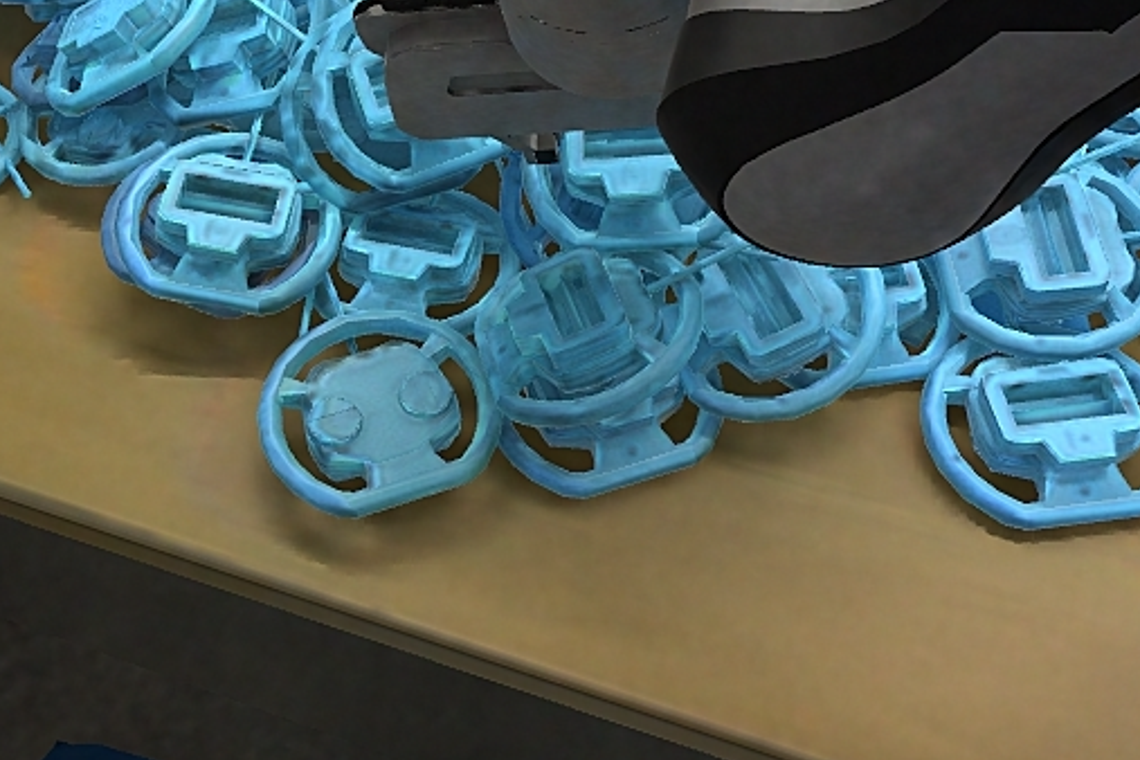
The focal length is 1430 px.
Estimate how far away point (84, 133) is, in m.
0.759
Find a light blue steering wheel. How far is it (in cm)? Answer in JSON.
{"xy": [558, 313], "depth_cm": 63.5}
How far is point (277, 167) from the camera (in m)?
0.706
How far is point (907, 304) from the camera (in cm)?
65.0
